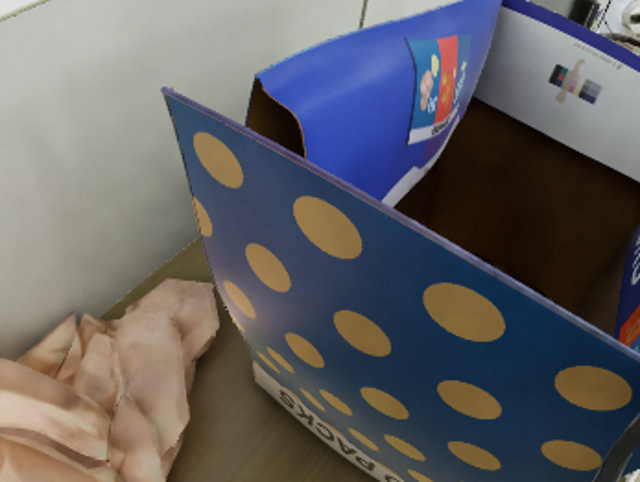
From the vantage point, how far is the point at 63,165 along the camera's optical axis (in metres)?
0.243

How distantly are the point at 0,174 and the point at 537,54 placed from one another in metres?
0.341

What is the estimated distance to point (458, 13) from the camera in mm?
217

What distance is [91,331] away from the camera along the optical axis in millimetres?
285

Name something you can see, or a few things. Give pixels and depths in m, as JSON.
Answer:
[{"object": "blue box", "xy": [456, 194], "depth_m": 0.373}, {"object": "peach cloth", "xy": [28, 431], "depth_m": 0.195}]

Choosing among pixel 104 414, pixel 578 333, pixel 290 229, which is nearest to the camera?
pixel 578 333

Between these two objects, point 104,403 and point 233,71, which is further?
point 233,71

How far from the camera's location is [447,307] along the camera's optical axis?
9.8cm

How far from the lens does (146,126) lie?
11.20 inches

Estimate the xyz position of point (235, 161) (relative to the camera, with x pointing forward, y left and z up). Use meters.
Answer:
(0.116, 0.022, 0.021)

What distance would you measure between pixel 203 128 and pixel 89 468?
0.196 metres

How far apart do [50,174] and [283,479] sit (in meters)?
0.235

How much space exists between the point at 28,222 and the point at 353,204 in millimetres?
237

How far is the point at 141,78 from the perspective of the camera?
25.9 centimetres

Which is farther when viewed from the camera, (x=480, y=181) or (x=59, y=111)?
(x=480, y=181)

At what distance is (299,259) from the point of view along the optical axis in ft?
0.419

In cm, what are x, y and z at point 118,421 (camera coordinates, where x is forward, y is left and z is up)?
(22.3, 11.7, -9.7)

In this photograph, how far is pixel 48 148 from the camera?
22.9 centimetres
